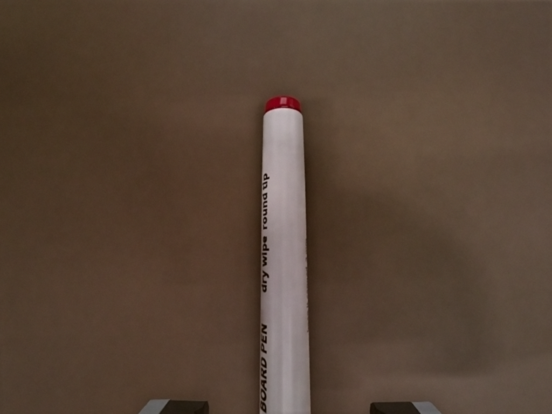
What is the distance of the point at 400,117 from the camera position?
4.47 inches

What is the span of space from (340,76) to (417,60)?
3.1 centimetres

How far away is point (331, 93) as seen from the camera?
116 mm

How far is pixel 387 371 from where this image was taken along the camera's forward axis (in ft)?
0.327

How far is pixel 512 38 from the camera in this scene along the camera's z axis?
0.385 feet

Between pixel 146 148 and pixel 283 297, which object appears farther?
pixel 146 148

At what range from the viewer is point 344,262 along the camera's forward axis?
0.106 m

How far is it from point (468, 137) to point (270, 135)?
0.250 feet

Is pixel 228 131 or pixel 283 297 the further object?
pixel 228 131

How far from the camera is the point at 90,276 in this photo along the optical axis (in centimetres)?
10.7

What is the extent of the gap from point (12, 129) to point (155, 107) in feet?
0.190

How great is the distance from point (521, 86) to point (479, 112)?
0.020 metres

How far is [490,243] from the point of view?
105 millimetres

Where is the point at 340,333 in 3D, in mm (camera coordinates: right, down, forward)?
(22, 44, 102)

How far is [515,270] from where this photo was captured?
4.08 inches

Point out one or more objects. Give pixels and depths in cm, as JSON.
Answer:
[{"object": "pen", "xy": [288, 394], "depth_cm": 8.4}]

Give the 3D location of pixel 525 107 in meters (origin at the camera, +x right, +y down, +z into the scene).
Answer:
(0.096, -0.038, 0.113)
